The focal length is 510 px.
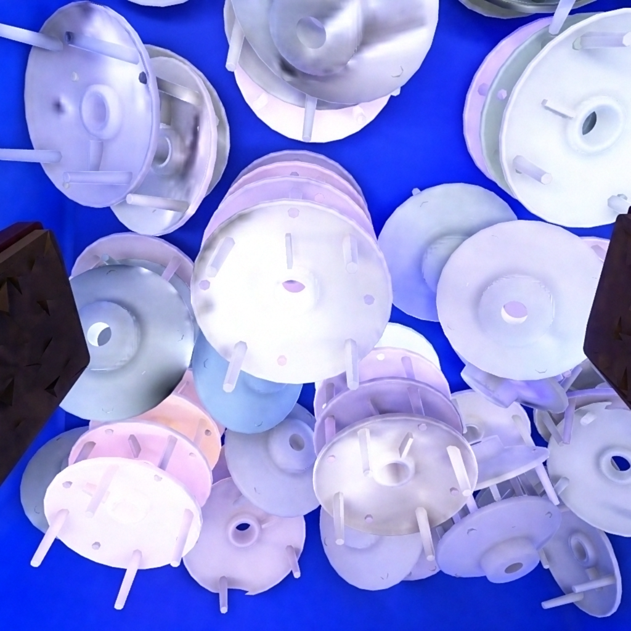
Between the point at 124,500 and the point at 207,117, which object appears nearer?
the point at 207,117

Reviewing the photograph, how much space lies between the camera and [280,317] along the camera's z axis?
228mm

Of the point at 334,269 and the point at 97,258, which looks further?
the point at 97,258

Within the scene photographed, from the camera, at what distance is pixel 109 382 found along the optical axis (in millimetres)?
257

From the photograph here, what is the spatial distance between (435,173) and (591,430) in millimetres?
202

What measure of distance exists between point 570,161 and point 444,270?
0.260 feet

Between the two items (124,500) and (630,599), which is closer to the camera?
(124,500)

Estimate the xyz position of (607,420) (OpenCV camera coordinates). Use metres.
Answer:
(0.193, 0.069, 0.335)

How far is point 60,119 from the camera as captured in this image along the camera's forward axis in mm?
243

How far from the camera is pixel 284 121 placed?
0.878 feet

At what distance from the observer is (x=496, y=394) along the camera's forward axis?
0.983 feet

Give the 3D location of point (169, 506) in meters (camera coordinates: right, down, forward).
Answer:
(-0.081, 0.107, 0.283)

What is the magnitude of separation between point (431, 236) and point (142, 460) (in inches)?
8.41

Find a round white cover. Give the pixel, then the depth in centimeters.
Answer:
(244, 309), 22.5 centimeters

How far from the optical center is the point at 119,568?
13.36 inches

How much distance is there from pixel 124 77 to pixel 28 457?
0.28 metres

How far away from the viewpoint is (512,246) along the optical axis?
25.0 centimetres

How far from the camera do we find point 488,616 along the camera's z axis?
38.1 centimetres
